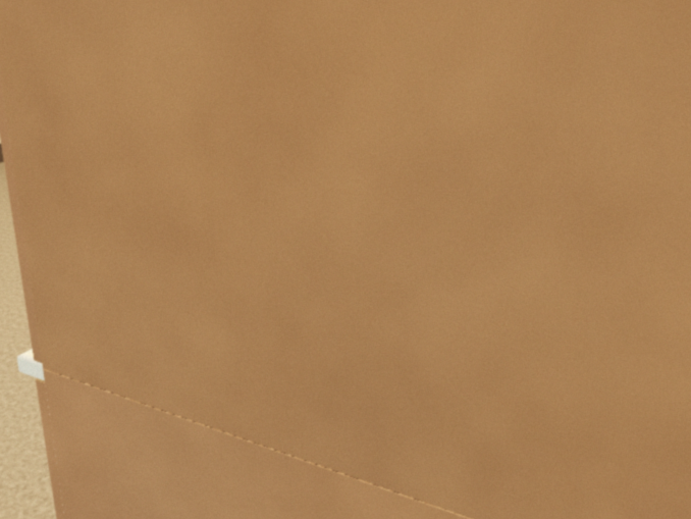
**From the camera, how far is the spot at pixel <671, 407> (centimetres)? Tell me briefly.**
The depth of the spot at pixel <671, 407> is 17.0 centimeters.

**Distance of the spot at pixel <516, 176> from the lens (centimetres)? Answer in a sentence.**
The image puts the spot at pixel <516, 176> at a depth of 16.9 centimeters.

**Measure the straight-line distance from the spot at pixel <223, 21> to the spot at pixel <671, 407>. Report lengths in centimetres. Answer in a sentence.**
The distance separating the spot at pixel <223, 21> and the spot at pixel <671, 407> is roughly 17.2 centimeters.

**Along the viewing direction, how far away is the spot at pixel <223, 21> (centimetres)? Answer in a sentence.**
From the viewpoint of this photo, the spot at pixel <223, 21> is 19.2 centimeters away.

